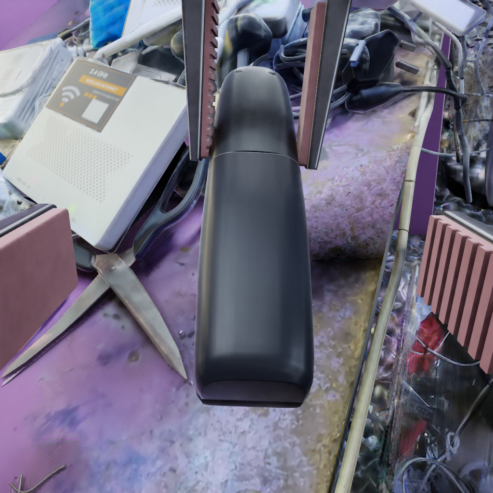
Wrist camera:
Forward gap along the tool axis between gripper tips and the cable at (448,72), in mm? 292 millimetres
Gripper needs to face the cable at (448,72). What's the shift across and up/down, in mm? right: 179 millimetres, then up: 56 millimetres
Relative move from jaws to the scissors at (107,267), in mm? left: 111 millimetres, then down: 91 millimetres, then forward: 192 millimetres
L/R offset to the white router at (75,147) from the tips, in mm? left: 148 millimetres
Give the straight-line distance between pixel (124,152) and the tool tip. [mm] 243 millimetres
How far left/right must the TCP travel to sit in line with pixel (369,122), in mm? right: 107 millimetres
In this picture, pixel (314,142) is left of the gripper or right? right
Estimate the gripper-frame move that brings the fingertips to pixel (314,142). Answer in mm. right: 25 millimetres, then up: 18 millimetres, then forward: 57 millimetres
